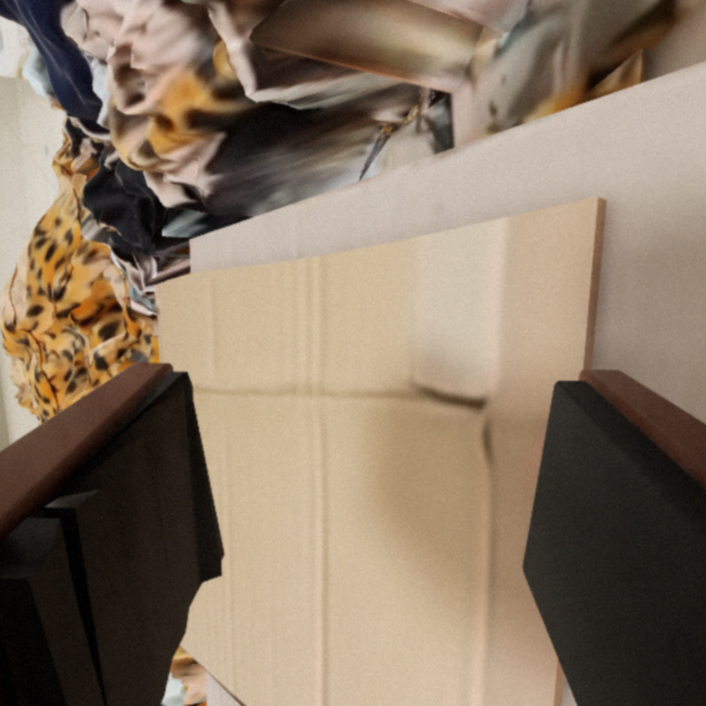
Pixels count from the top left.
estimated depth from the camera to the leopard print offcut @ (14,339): 554 mm
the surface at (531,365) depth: 128 mm
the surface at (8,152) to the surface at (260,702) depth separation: 1285 mm
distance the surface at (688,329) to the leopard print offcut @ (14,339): 592 mm
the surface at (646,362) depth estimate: 113 mm
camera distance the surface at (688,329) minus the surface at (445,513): -37 mm
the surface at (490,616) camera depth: 132 mm
